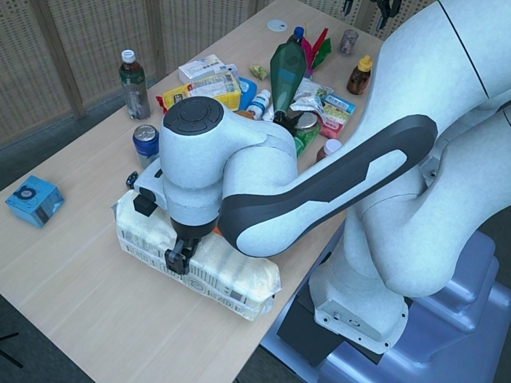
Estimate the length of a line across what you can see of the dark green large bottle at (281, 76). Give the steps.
Physical size ≈ 9.8 cm
Edges: (269, 71), (299, 84)
Size in pixels = √((299 − 269)² + (84 − 71)²) = 33 px
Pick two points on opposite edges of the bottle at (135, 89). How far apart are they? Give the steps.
Physical size ≈ 6.0 cm
Edges: (123, 92), (146, 88)
Size in pixels = √((146 − 123)² + (92 − 88)²) = 23 px
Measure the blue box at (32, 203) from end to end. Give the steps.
Physical size ≈ 10.9 cm
Edges: (20, 218), (50, 183)
Size in pixels = √((50 − 20)² + (218 − 183)²) = 46 px
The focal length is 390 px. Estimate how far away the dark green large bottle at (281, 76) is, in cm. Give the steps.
Depth = focal length × physical size / size in pixels = 390 × 9.8 / 33 = 115.8 cm
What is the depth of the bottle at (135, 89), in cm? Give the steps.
Depth = focal length × physical size / size in pixels = 390 × 6.0 / 23 = 101.7 cm
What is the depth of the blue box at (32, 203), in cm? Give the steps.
Depth = focal length × physical size / size in pixels = 390 × 10.9 / 46 = 92.4 cm
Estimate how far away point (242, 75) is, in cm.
127.4
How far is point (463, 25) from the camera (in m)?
0.341
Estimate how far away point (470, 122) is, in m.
0.924
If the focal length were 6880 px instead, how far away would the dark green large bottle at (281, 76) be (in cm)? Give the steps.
Depth = focal length × physical size / size in pixels = 6880 × 9.8 / 33 = 2043.2 cm
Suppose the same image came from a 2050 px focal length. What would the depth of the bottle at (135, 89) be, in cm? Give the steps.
Depth = focal length × physical size / size in pixels = 2050 × 6.0 / 23 = 534.8 cm
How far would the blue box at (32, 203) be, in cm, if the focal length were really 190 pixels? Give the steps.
Depth = focal length × physical size / size in pixels = 190 × 10.9 / 46 = 45.0 cm
